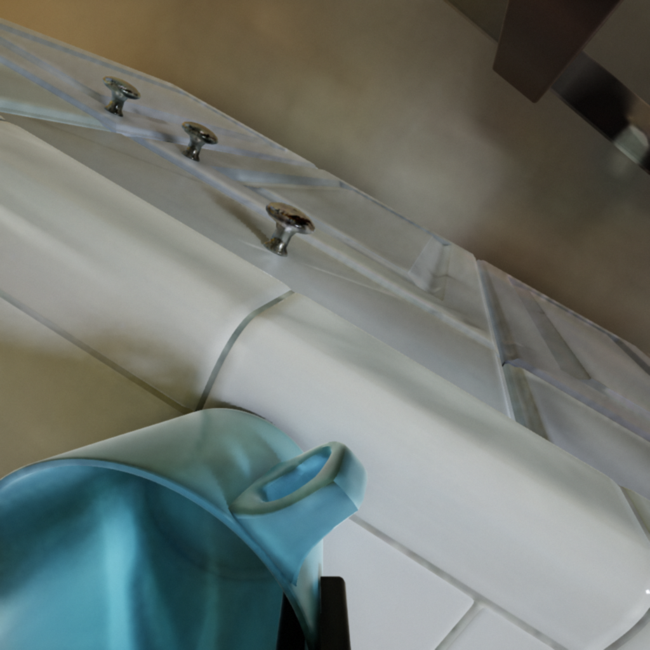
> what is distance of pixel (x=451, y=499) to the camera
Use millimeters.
165
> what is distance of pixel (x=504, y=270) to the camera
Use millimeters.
1032
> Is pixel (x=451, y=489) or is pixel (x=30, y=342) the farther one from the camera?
pixel (x=30, y=342)
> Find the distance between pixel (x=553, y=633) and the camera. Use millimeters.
170
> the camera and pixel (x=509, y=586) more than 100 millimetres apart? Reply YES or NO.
YES
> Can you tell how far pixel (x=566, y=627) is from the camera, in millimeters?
168
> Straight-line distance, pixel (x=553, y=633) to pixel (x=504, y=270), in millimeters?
932
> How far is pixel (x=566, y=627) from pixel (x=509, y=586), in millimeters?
22
